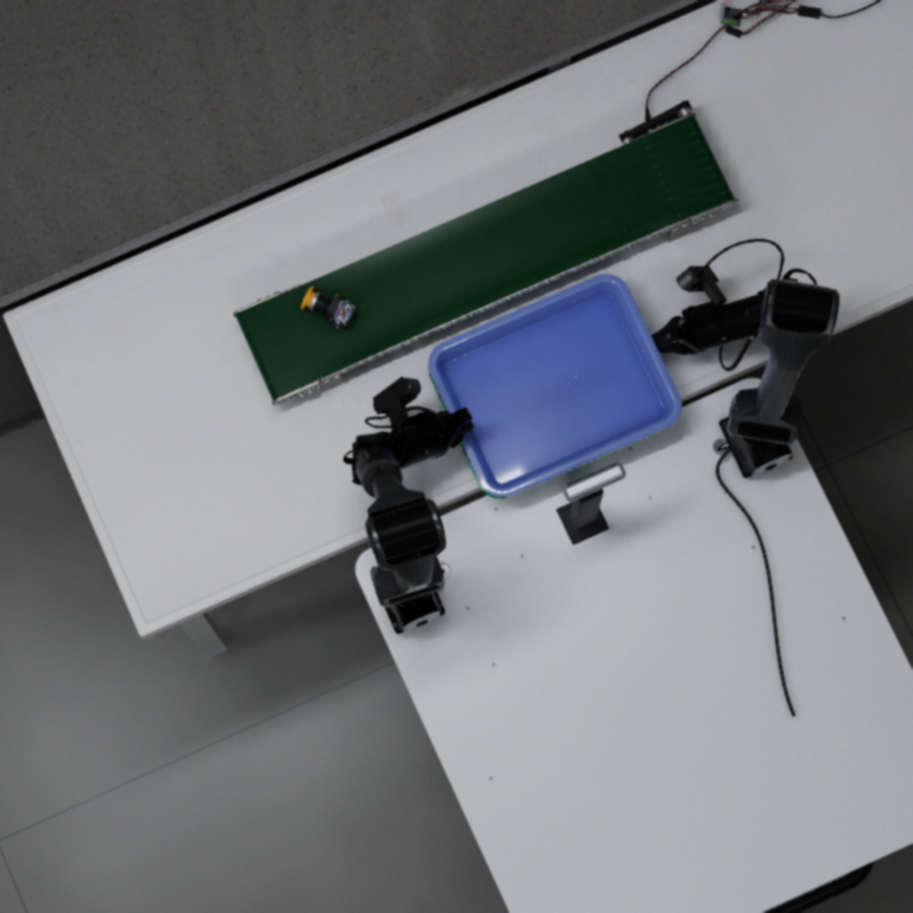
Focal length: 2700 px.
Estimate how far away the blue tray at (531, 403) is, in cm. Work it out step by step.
Actual span ≈ 25.2 cm
Edge pixels: (521, 308), (588, 462)
Span in pixels = √((588 − 521)² + (462 − 308)²) = 168 px
Distance = focal length × actual span / span in pixels = 2700 × 25.2 / 168 = 405.0 cm
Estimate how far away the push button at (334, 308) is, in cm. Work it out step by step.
Actual span ≈ 7.6 cm
Edge pixels: (305, 294), (351, 317)
Span in pixels = √((351 − 305)² + (317 − 294)²) = 51 px
Distance = focal length × actual span / span in pixels = 2700 × 7.6 / 51 = 402.4 cm
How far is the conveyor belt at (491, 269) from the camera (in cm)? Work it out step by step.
Actual span ≈ 14.9 cm
Edge pixels: (466, 212), (505, 302)
Span in pixels = √((505 − 466)² + (302 − 212)²) = 98 px
Distance = focal length × actual span / span in pixels = 2700 × 14.9 / 98 = 410.5 cm
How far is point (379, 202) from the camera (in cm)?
412.4
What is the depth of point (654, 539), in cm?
400.5
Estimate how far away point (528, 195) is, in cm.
404.2
